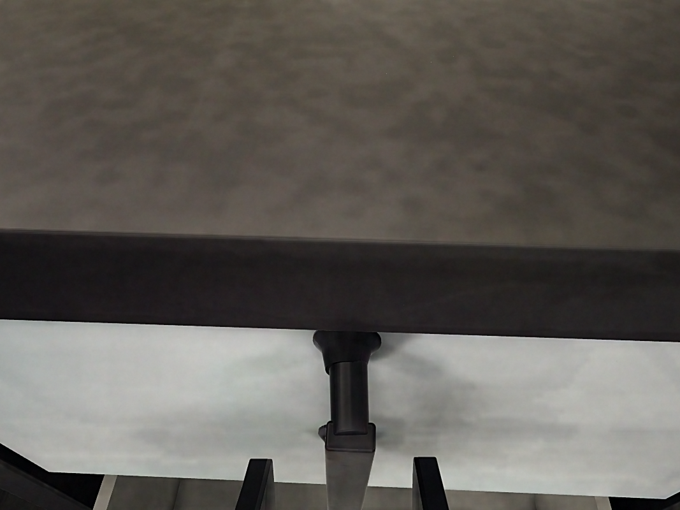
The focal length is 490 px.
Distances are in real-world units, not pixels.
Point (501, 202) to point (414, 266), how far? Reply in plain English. Just about 0.9 inches.
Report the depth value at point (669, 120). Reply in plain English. It's about 4.7 inches away.
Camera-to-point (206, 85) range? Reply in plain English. I'd say 5.3 inches.
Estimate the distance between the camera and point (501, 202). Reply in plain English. Depth: 4.1 inches.
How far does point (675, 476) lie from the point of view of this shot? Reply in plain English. Roughly 8.7 inches.
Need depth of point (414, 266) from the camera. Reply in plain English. Estimated at 4.1 inches.
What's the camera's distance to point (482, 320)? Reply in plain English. Maybe 4.7 inches.
